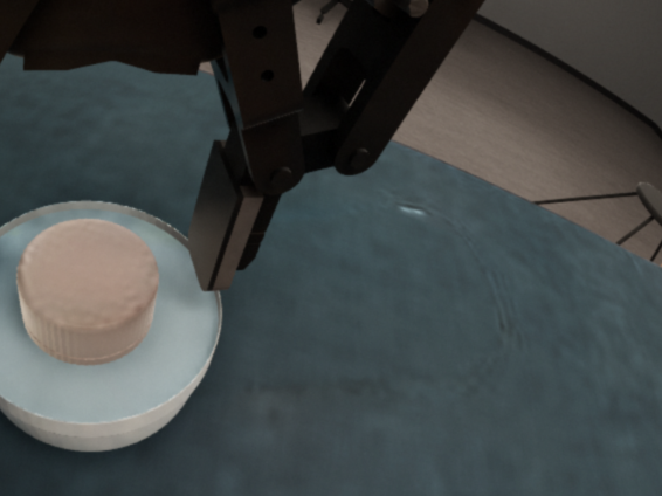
The camera is separated from the point at 107,398 by 115 mm.
The actual distance between the point at 253,132 and the point at 180,28 is close to 28 mm.
The point at 188,0 lies at a distance from the point at 289,49 of about 19 mm.
Out of the point at 45,226 and the point at 253,132, the one further from the camera is the point at 45,226.
